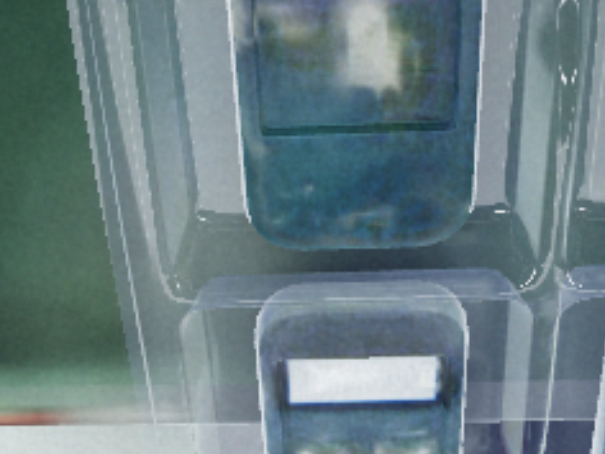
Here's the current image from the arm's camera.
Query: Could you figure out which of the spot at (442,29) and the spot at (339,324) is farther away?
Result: the spot at (339,324)
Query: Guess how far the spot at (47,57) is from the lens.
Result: ~29.9 cm
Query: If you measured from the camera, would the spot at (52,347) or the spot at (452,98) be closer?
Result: the spot at (452,98)
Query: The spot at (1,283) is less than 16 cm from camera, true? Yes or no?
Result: no
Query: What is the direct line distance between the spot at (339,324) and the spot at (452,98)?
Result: ~6.6 cm
